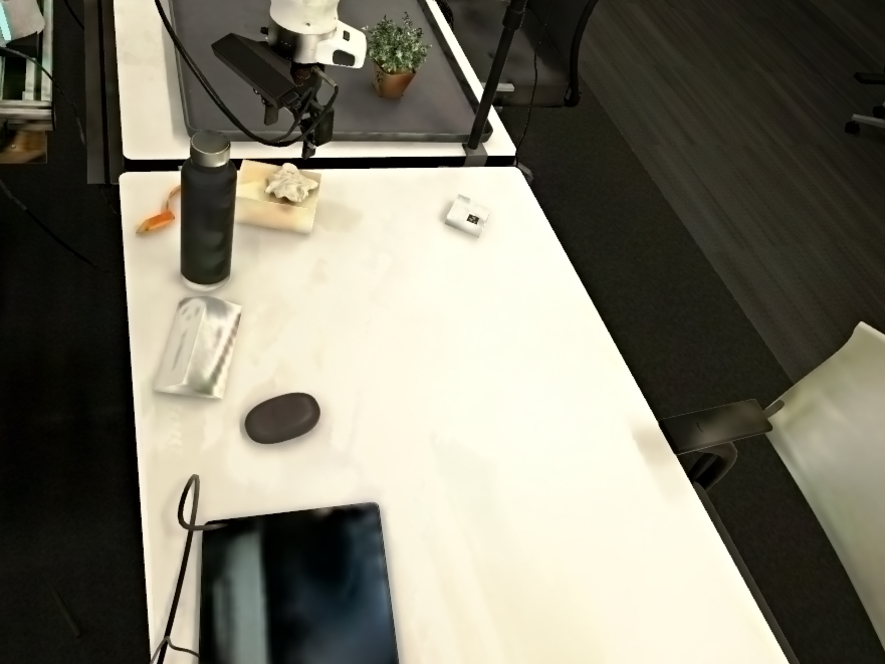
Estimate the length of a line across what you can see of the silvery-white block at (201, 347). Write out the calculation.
Real span ≈ 9.1 cm
Endpoints: (166, 340), (231, 354)
Apparent span = sqrt((231 - 166)^2 + (354 - 340)^2) = 66 px
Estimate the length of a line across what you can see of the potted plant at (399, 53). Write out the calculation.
Real span ≈ 13.0 cm
Endpoints: (372, 60), (430, 47)
Apparent span = sqrt((430 - 372)^2 + (60 - 47)^2) = 59 px
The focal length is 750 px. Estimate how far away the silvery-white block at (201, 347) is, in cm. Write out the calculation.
Depth = focal length * real span / apparent span = 750 * 9.1 / 66 = 103.4 cm
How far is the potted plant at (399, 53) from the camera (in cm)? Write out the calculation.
Depth = focal length * real span / apparent span = 750 * 13.0 / 59 = 165.3 cm
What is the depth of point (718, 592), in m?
1.058
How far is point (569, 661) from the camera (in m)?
0.930
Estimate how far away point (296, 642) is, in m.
0.845
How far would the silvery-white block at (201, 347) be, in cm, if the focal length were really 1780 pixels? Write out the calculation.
Depth = focal length * real span / apparent span = 1780 * 9.1 / 66 = 245.4 cm
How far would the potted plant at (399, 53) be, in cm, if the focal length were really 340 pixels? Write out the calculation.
Depth = focal length * real span / apparent span = 340 * 13.0 / 59 = 74.9 cm
